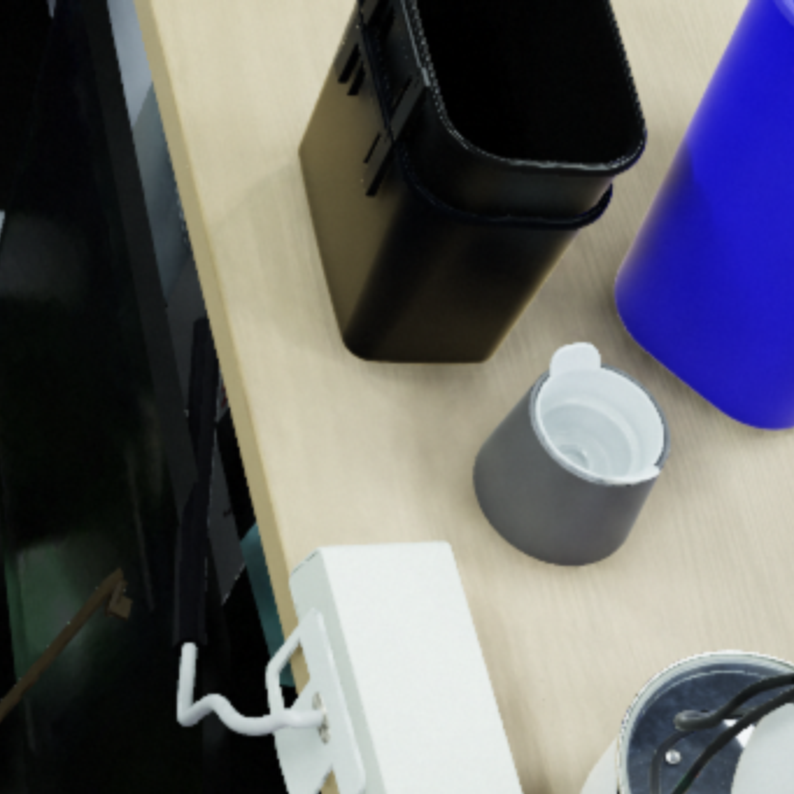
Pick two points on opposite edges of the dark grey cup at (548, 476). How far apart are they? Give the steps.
True size ≈ 10.0 cm
Edges: (496, 426), (621, 546)
Size in the image = √((621 − 496)² + (546 − 426)²) = 173 px
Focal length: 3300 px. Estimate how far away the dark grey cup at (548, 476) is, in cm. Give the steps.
Distance from the camera = focal length × true size / size in the image = 3300 × 10.0 / 173 = 190.8 cm
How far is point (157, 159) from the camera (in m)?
2.73
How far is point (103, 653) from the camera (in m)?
2.33
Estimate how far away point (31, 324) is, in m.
2.47
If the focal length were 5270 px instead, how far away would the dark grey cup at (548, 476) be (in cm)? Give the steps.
Distance from the camera = focal length × true size / size in the image = 5270 × 10.0 / 173 = 304.6 cm
